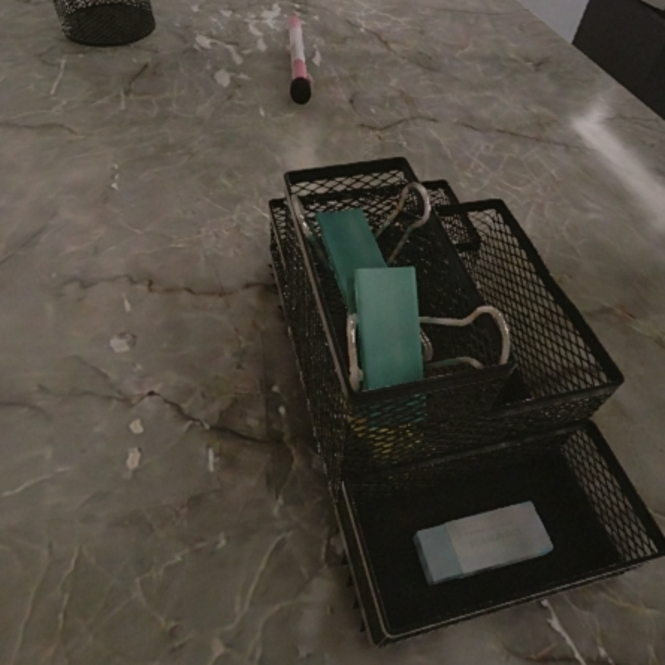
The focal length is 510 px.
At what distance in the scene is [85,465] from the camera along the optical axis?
22.2 cm

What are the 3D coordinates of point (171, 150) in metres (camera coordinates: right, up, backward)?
(-0.113, 0.128, -0.359)

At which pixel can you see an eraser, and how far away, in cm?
(478, 540), 19.9 cm

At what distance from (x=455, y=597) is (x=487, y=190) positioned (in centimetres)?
25.6

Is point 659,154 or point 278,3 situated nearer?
point 659,154

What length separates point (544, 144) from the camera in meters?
0.385

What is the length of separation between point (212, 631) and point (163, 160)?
289 mm

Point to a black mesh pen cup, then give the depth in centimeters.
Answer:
(130, 29), 46.1 centimeters

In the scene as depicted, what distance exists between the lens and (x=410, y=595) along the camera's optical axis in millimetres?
195

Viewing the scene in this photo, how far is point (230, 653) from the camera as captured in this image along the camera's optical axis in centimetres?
18.4

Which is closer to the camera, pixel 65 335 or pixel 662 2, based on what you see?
pixel 65 335

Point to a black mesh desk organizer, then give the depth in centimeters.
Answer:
(514, 456), 21.6 centimeters

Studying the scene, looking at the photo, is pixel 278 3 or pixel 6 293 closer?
pixel 6 293

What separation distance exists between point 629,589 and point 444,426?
0.111 metres

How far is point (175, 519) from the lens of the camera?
0.210 metres

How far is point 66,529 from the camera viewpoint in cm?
20.6

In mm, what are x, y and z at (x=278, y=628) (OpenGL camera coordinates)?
(-20, -109, -189)

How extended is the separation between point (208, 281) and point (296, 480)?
126 mm

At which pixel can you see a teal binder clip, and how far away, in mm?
(350, 227), 210 mm

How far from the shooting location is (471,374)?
0.143 m

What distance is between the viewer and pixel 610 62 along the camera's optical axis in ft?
1.977
